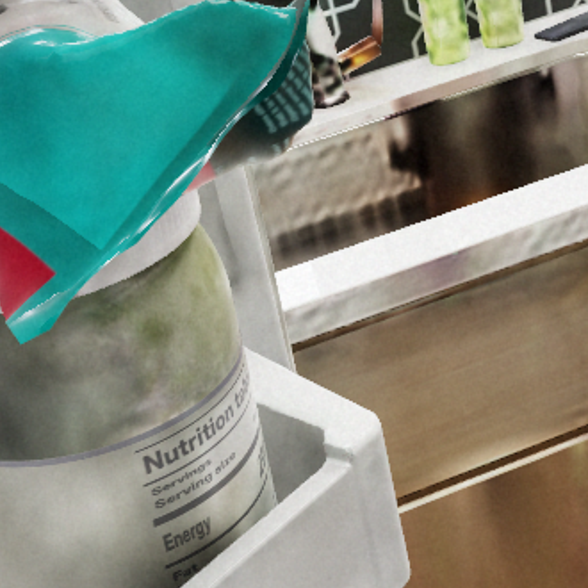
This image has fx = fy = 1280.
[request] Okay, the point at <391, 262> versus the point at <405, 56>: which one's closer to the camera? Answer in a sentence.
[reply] For the point at <391, 262> versus the point at <405, 56>, closer to the camera is the point at <391, 262>.
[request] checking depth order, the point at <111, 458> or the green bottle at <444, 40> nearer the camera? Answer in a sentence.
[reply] Out of the point at <111, 458> and the green bottle at <444, 40>, closest to the camera is the point at <111, 458>.
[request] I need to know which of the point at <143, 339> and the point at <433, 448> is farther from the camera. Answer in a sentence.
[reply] Depth comparison of the point at <143, 339> and the point at <433, 448>: the farther is the point at <433, 448>.
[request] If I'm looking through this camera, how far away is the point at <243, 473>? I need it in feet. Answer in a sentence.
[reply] The scene depth at the point at <243, 473> is 1.0 ft.
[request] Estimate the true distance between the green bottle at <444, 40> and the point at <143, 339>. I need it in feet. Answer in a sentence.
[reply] The real-world distance between the green bottle at <444, 40> and the point at <143, 339> is approximately 5.1 ft.
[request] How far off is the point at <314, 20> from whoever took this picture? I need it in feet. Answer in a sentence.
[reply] From the viewpoint of this photo, the point at <314, 20> is 5.6 ft away.
